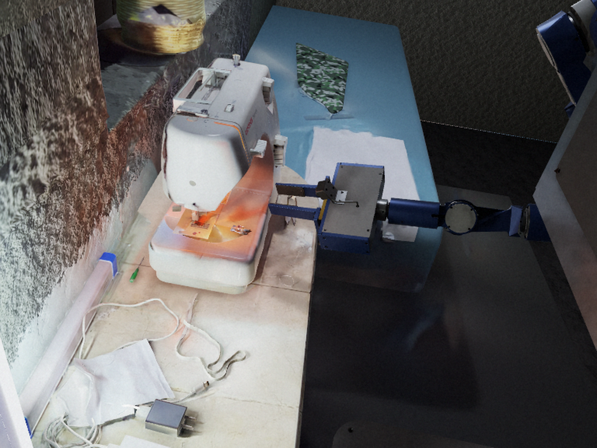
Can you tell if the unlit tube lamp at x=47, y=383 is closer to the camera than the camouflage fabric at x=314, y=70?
Yes
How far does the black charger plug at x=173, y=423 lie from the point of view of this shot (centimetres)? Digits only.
65.7
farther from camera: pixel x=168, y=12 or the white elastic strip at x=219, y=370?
pixel x=168, y=12
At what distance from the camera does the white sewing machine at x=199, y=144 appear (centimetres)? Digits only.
72.2
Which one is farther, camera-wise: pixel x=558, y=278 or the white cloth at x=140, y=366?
pixel x=558, y=278
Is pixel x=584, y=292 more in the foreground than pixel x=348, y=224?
Yes
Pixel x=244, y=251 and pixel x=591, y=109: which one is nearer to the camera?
pixel x=591, y=109
